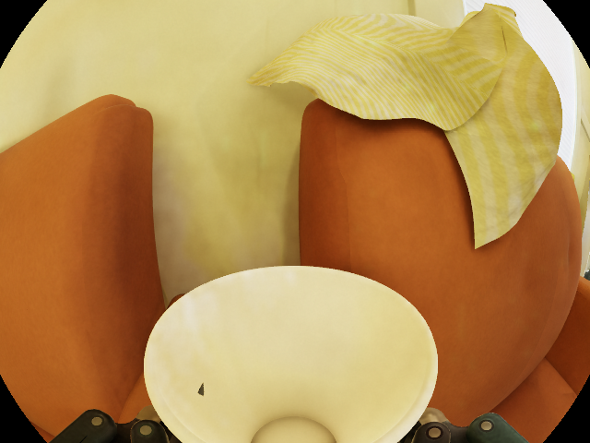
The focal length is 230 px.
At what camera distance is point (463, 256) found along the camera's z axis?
0.120 meters

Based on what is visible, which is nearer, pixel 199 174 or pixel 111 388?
pixel 111 388

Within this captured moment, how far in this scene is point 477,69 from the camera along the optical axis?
10.9 cm

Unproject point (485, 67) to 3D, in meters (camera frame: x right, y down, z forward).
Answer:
(0.148, -0.119, 0.105)

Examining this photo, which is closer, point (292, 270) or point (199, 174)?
point (292, 270)

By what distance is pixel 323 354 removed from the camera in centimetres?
10.4

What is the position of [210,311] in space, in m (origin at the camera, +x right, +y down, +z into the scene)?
(-0.035, 0.038, 0.087)

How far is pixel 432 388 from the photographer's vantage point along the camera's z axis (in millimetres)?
36

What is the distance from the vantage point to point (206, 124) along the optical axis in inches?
9.08

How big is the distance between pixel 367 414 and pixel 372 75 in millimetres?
188

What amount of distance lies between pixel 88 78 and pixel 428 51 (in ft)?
1.204

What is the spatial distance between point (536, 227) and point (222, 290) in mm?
278

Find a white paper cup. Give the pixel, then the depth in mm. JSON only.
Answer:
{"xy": [366, 364], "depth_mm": 85}

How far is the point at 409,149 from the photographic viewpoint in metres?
0.129

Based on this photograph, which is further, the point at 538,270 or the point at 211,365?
the point at 538,270

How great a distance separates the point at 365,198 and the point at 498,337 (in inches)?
6.70

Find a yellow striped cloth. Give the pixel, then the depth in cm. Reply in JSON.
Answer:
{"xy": [492, 60], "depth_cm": 9.9}

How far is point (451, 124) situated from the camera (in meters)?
0.128

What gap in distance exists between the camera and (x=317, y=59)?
12.3cm
